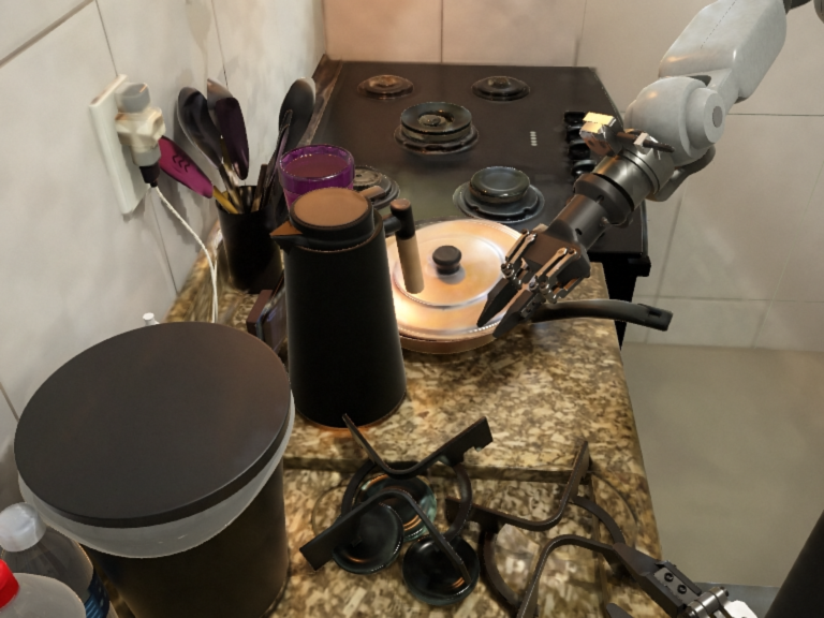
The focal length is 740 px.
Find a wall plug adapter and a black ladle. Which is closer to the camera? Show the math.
Wall plug adapter: pixel (143, 123), depth ~ 75.9 cm
Black ladle: pixel (207, 140), depth ~ 98.8 cm
Compare the depths: 75.9 < 98.8
Closer to the camera: wall plug adapter
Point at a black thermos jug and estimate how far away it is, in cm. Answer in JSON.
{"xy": [324, 370], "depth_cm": 80.9}
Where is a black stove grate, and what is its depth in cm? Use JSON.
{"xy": [310, 552], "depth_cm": 72.2}
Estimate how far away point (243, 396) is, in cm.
59.4
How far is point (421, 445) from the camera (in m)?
0.84
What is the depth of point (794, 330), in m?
2.23
